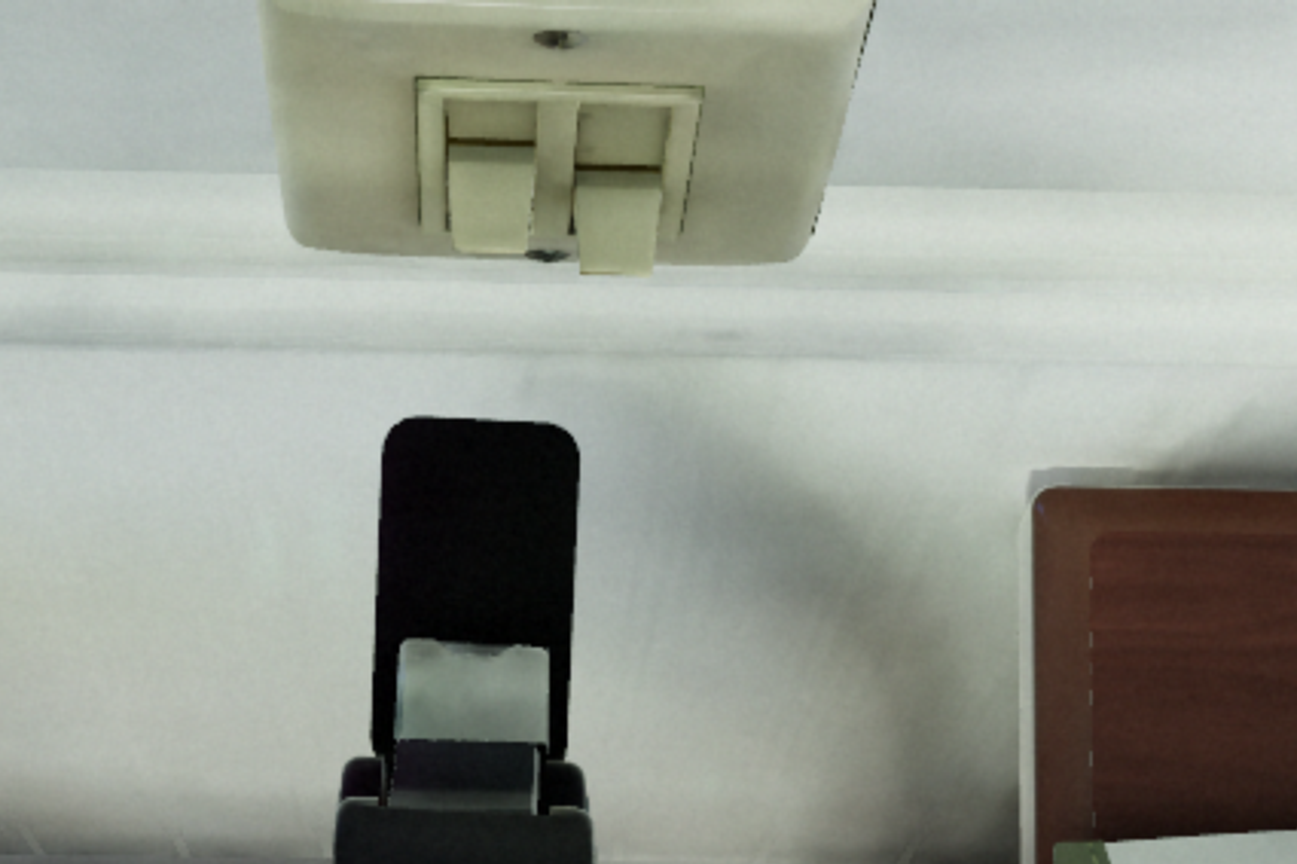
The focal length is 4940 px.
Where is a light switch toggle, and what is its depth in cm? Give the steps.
Location: (502, 215)
Edges: (491, 138), (491, 253)
Apparent size = 253 − 138 = 115 px
True size ≈ 1.4 cm
Depth = focal length × true size ÷ apparent size = 4940 × 1.4 ÷ 115 = 60.1 cm
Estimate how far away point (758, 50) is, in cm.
56.1
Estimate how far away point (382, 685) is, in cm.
54.2
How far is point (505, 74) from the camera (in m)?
0.570
